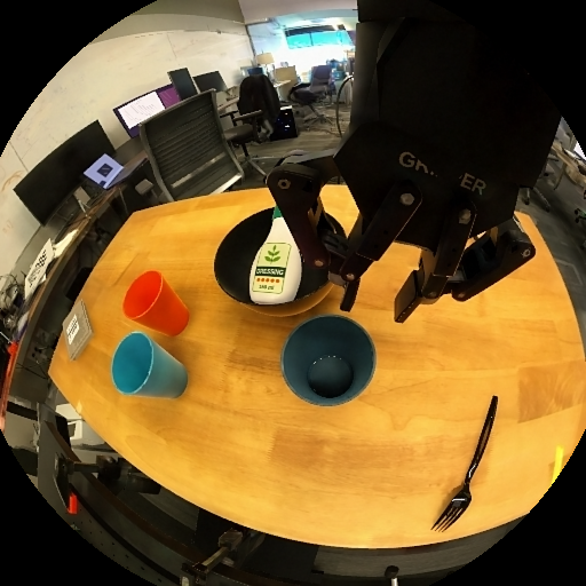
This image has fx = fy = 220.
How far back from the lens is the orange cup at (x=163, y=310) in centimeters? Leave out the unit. 25.3
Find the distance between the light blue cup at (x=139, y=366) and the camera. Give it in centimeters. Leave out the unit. 23.8
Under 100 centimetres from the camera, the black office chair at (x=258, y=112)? no
